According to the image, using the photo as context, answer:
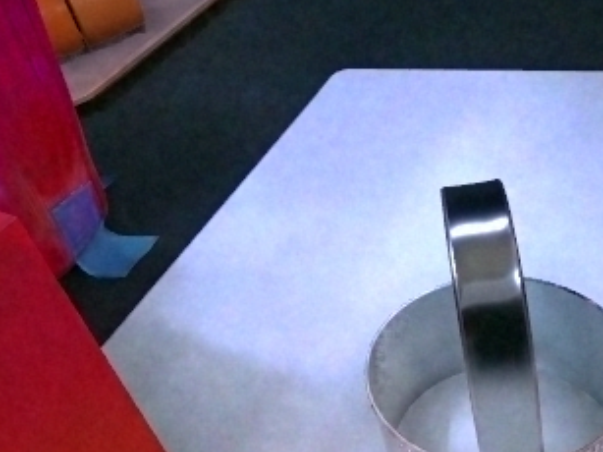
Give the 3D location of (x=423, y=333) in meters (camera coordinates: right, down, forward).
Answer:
(0.031, 0.027, 0.176)

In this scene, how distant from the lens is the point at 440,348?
18.2cm

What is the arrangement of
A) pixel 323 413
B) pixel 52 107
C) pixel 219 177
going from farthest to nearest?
pixel 219 177, pixel 52 107, pixel 323 413

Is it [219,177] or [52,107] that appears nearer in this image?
[52,107]

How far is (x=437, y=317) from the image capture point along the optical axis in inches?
6.89

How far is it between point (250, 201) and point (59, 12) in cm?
23.5

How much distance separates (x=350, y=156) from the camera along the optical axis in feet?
0.959

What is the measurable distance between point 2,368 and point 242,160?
0.202m

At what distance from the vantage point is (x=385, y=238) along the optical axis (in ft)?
0.801

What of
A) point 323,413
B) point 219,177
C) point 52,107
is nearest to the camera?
point 323,413

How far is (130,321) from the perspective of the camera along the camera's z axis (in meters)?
0.244

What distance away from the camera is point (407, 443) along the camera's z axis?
13.7cm

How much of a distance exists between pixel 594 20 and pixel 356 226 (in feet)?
0.607

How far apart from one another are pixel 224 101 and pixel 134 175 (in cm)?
6.8

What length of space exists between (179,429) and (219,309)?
4.8cm

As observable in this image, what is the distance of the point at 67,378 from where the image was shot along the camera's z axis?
5.58 inches

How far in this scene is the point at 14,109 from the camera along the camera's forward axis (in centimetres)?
24.4

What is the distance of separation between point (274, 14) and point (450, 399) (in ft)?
1.078

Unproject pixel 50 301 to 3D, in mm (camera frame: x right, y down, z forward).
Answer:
(-46, 14, 135)

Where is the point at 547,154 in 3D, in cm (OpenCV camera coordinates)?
(9.2, -2.7, 26.0)

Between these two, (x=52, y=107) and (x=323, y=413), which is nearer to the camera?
(x=323, y=413)

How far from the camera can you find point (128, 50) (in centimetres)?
45.8
